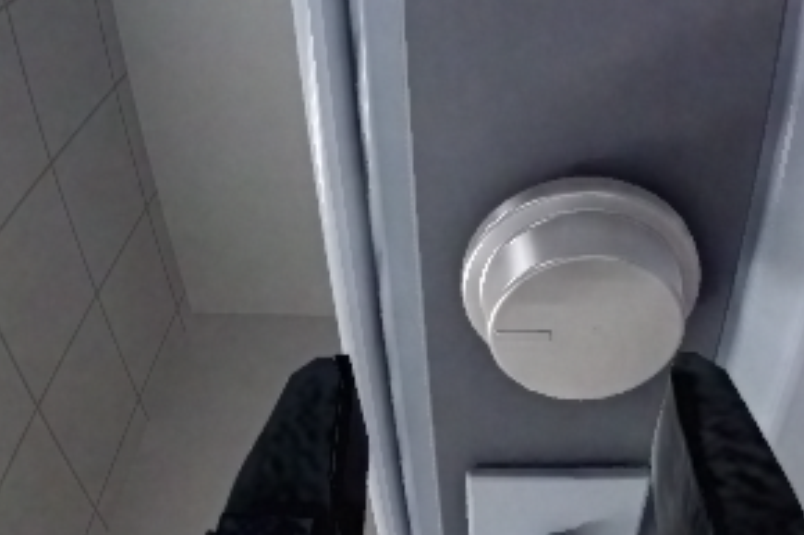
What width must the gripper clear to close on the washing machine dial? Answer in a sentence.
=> I'd put it at 0.049 meters.
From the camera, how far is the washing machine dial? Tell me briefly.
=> Depth: 0.151 meters.
